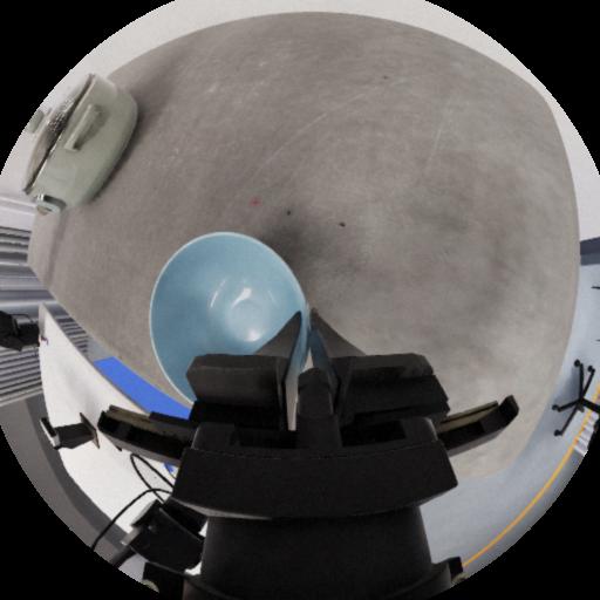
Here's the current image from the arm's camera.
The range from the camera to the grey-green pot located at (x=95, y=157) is 184 mm.
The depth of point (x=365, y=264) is 192 mm.
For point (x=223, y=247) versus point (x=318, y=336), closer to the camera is point (x=318, y=336).
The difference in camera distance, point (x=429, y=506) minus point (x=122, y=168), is 628 mm.
